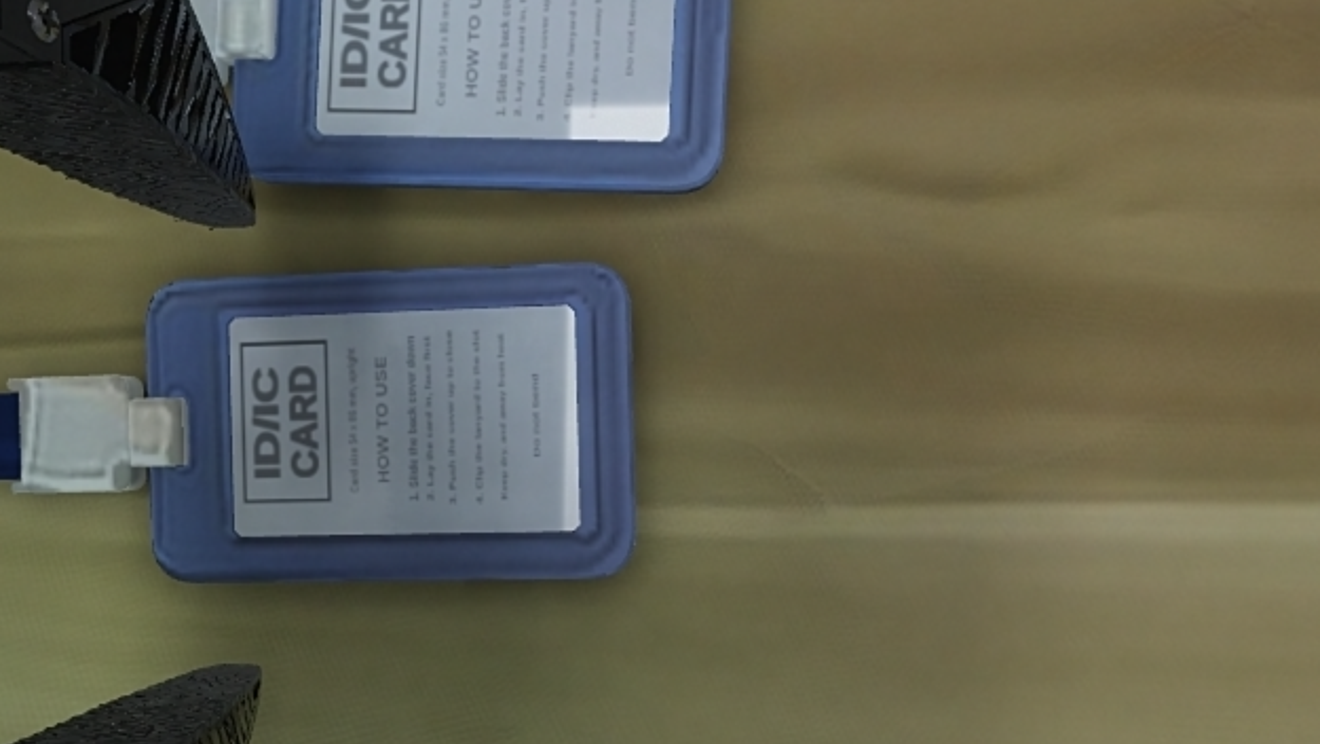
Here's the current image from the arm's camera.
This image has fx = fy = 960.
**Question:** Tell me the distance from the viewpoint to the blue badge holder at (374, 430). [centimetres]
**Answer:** 21 centimetres

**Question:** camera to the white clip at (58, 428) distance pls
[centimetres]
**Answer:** 22 centimetres

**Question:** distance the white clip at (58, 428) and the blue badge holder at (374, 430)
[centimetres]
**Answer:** 7 centimetres

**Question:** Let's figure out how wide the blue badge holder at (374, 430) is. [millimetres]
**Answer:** 68 millimetres

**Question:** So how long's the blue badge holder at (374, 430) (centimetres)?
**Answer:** 10 centimetres

